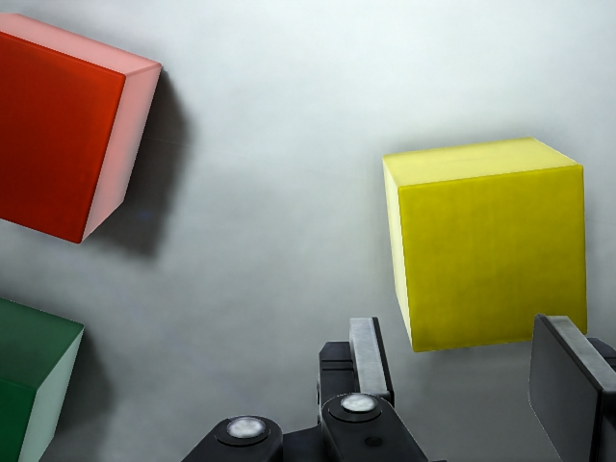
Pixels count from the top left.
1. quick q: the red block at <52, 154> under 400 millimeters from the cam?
Yes
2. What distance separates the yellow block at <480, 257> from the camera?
About 206 millimeters
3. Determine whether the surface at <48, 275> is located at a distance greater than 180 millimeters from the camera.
Yes
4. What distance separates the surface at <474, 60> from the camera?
About 240 millimeters
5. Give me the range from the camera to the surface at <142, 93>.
About 224 millimeters
